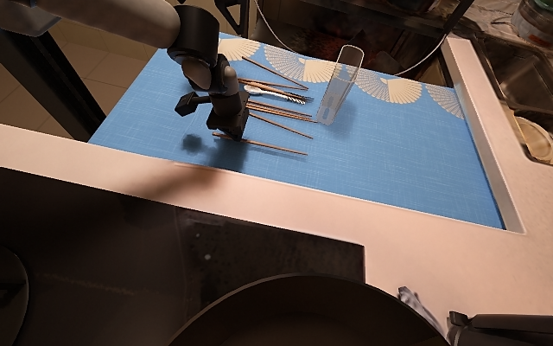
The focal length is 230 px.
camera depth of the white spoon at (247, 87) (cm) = 65.5
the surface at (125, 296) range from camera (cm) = 34.0
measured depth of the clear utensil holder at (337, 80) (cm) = 52.1
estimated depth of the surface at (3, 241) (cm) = 35.0
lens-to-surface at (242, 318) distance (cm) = 24.9
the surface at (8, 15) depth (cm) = 46.1
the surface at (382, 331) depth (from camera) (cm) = 25.6
